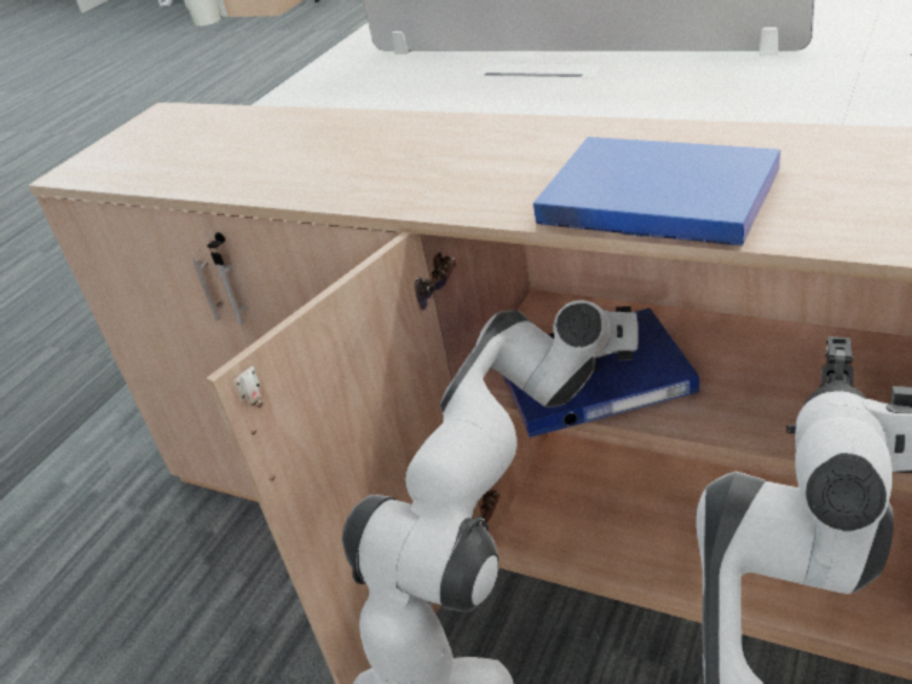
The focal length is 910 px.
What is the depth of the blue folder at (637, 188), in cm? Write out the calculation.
Real size ~ 32.1 cm
Opposite edges: (550, 183), (766, 197)
Apparent size = sqrt((766 - 550)**2 + (197 - 183)**2) = 216 px
Distance from the camera = focal length * real size / apparent size = 910 * 32.1 / 216 = 135.2 cm
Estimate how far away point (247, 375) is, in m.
1.28
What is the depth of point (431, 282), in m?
1.56
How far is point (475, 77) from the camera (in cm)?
233.2
